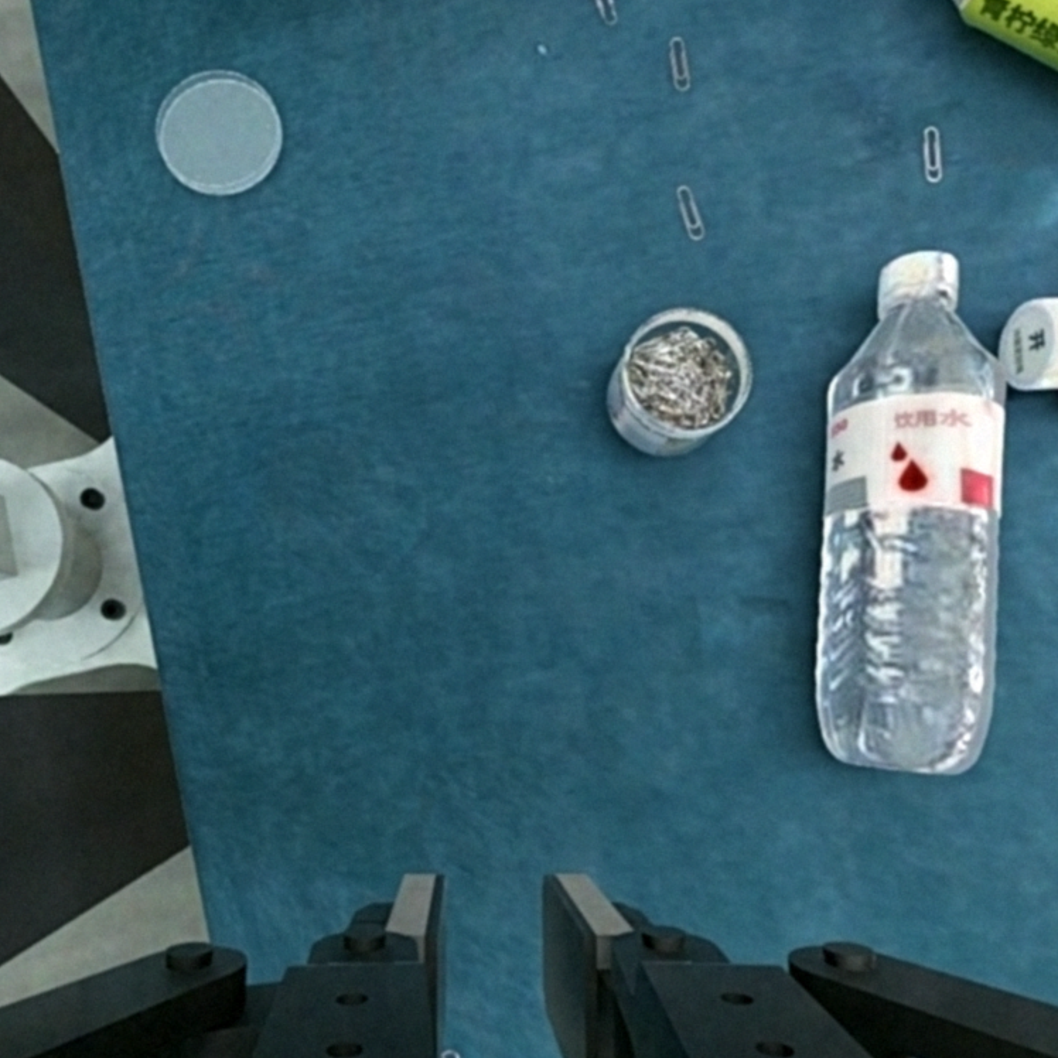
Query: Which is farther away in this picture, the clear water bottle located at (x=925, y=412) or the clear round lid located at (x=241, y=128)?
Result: The clear round lid.
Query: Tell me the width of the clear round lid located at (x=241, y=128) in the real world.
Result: Approximately 2.4 inches.
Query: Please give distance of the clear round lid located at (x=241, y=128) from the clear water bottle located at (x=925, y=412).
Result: Approximately 13.9 inches.
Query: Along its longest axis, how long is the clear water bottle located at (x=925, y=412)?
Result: Approximately 8.1 inches.
